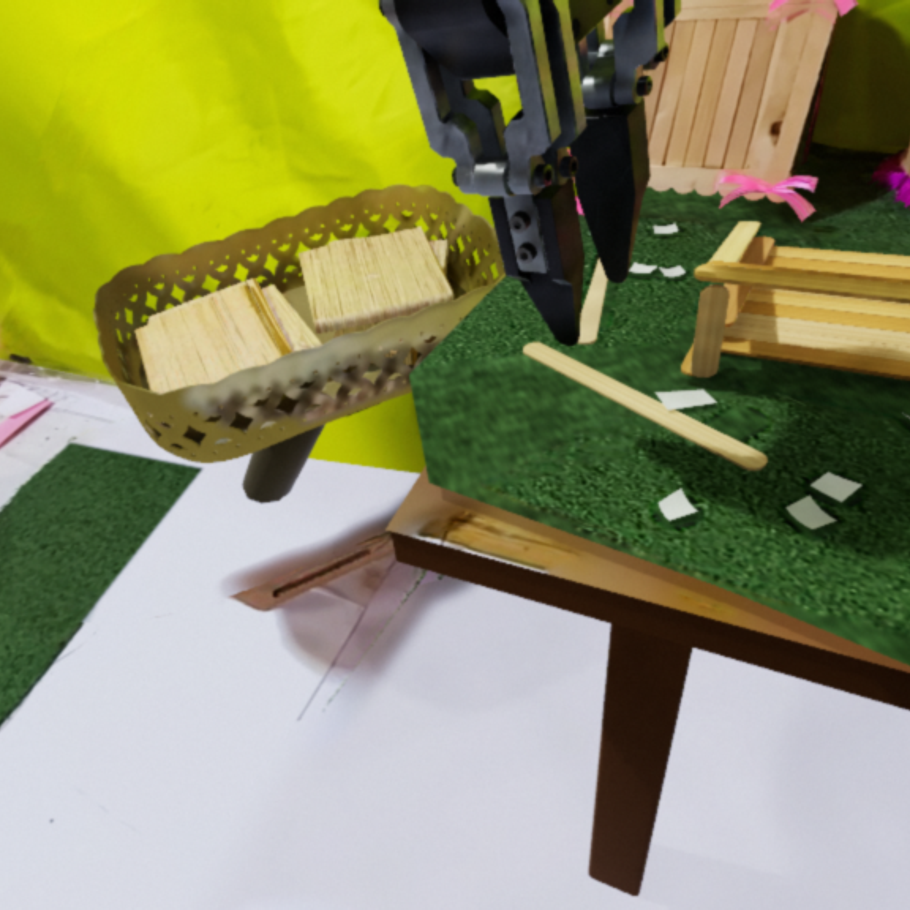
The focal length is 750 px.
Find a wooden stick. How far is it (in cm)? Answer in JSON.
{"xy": [735, 449], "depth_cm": 25.6}
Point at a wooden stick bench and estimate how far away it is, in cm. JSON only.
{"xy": [755, 302], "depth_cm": 31.5}
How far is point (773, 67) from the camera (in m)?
0.348
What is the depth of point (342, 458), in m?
0.772
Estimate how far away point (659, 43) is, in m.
0.210
